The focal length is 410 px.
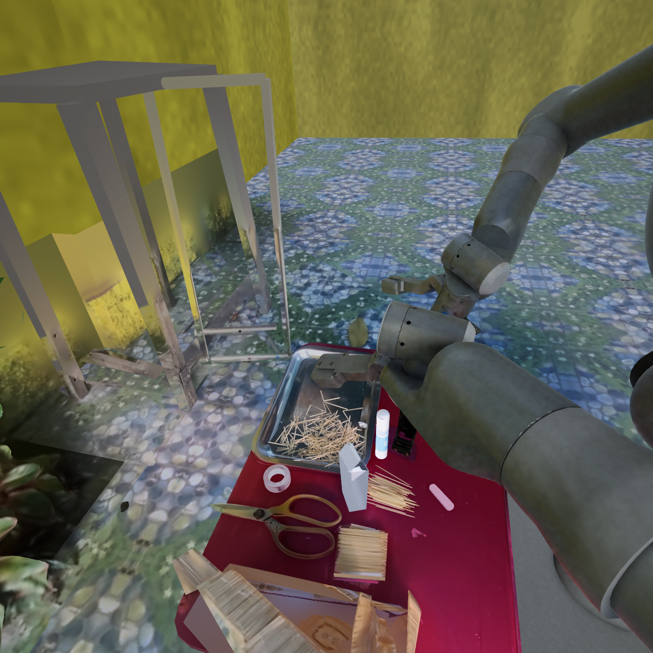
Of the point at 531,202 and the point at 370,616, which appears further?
the point at 531,202

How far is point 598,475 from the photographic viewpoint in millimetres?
218

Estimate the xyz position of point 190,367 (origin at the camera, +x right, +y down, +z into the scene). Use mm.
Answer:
(-477, 144, 1447)

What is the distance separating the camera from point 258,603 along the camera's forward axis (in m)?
0.482

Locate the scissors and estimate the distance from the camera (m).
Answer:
(261, 514), 0.642 m

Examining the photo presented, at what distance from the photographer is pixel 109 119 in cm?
164.4

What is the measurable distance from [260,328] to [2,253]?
30.64 inches

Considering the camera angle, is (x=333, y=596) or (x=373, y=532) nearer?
(x=333, y=596)

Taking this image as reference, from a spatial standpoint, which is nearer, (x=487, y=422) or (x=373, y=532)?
(x=487, y=422)

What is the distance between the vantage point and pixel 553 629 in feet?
2.274

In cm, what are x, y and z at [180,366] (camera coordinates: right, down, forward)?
(-44.7, 12.1, 127.0)

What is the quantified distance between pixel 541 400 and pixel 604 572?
10.0 cm

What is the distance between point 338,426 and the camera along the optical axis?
0.779 m

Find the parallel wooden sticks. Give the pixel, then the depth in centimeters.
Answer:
(364, 562), 57.4 centimeters

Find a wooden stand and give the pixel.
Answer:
[50, 86]

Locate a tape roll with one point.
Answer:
[281,468]

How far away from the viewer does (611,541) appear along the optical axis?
198 millimetres

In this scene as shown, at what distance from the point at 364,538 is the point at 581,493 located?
0.449 m

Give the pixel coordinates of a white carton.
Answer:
(349, 462)

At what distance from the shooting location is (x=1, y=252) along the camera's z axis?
1141 mm

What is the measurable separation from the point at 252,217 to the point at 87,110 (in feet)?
2.170

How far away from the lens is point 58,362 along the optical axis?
56.47 inches
